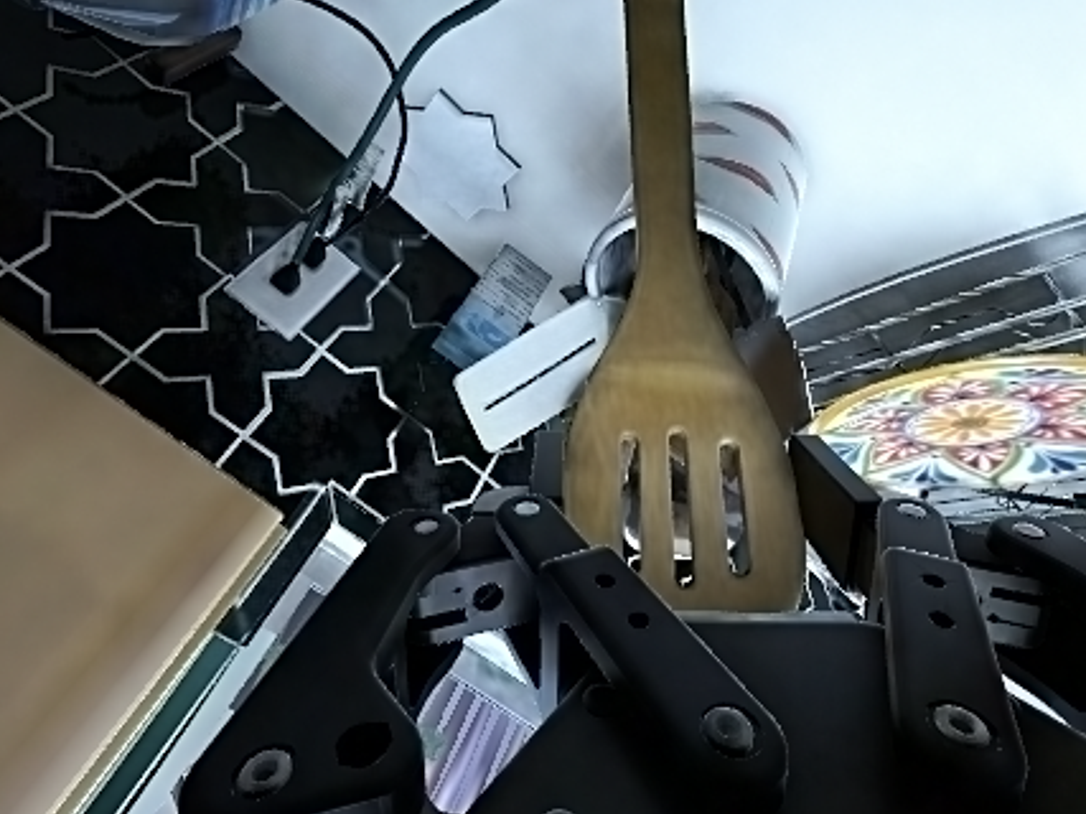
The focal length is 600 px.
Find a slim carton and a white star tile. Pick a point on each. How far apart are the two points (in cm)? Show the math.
Slim carton: at (494, 296), depth ≈ 65.1 cm
White star tile: at (453, 171), depth ≈ 64.5 cm
Offset in the image plane ≈ 13.9 cm
Depth offset = 65.1 − 64.5 = 0.6 cm
Distance = √(offset in the image plane² + depth offset²) = √(13.9² + 0.6²) = 13.9 cm
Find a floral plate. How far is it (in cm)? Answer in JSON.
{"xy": [1003, 410], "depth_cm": 49.1}
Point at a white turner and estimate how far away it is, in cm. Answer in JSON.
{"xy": [489, 372], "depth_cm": 46.0}
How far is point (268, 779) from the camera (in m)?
0.06
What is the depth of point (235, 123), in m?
0.63
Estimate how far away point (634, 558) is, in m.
0.73
